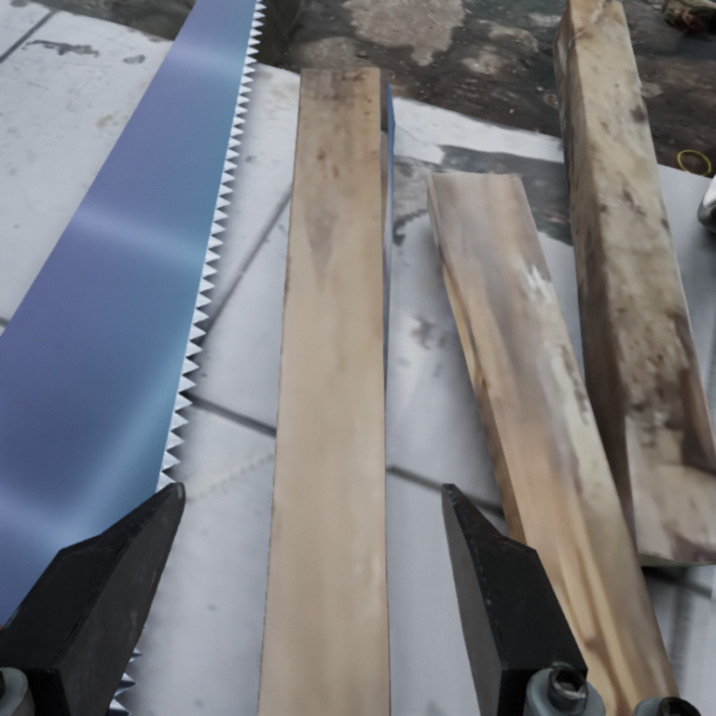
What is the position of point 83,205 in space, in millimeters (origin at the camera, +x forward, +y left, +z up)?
(265, 128, 71)

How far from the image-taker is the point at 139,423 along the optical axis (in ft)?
0.704

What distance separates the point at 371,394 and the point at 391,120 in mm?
172

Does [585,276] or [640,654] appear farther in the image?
[585,276]

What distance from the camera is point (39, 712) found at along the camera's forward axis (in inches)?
3.35

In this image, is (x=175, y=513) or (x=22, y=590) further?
(x=22, y=590)

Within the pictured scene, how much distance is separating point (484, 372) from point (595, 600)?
7.8 cm

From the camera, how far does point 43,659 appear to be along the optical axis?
0.273 feet

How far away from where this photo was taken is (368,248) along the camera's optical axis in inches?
7.45

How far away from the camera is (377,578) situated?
0.144 metres

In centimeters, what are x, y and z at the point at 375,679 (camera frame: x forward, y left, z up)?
(13.3, -0.4, -7.5)

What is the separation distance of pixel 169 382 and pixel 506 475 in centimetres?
13.1

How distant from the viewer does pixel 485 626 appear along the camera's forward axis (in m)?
0.093

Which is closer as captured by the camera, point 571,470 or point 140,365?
point 571,470

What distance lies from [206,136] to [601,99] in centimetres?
19.1

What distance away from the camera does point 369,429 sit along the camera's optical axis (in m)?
0.161

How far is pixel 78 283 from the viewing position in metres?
0.245
